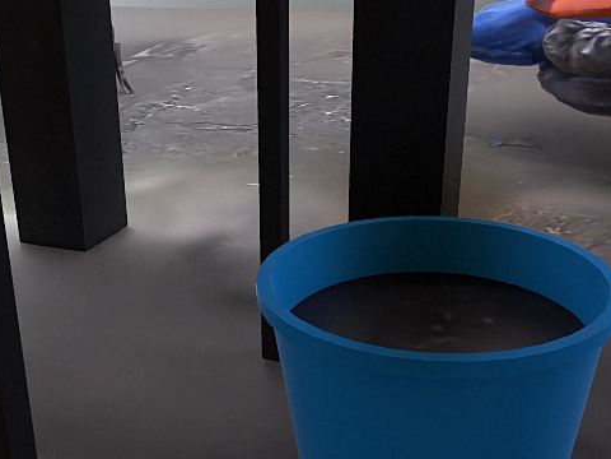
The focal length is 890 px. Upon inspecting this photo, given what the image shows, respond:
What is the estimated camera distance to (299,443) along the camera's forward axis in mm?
797

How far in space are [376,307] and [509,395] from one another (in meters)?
0.210

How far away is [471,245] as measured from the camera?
0.920 metres

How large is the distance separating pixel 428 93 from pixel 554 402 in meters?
0.622

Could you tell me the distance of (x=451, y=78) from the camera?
1.216m

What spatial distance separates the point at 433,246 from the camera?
3.053 ft

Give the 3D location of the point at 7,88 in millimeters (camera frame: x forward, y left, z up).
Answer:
(1482, 500, 235)

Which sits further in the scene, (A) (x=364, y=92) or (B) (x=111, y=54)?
(B) (x=111, y=54)

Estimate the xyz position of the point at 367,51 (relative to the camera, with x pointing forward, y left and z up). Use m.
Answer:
(1.236, -0.086, 0.247)

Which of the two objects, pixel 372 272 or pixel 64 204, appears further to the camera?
pixel 64 204

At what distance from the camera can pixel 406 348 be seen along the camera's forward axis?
776 millimetres

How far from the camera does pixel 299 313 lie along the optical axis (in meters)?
0.847

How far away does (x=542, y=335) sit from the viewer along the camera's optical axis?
2.606 ft

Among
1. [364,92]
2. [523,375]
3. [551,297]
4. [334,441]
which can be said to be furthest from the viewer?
[364,92]

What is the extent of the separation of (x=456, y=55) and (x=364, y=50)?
4.97 inches

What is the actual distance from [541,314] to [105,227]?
0.965 m

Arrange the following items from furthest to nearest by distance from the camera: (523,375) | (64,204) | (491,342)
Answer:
(64,204)
(491,342)
(523,375)

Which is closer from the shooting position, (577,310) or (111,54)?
(577,310)

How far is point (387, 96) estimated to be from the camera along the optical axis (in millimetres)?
1249

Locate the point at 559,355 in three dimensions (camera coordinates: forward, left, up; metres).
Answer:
(0.657, -0.187, -0.092)

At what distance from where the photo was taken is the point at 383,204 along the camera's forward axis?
1.313 metres

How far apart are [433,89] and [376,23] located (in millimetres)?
120

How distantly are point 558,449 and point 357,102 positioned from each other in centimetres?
65.9
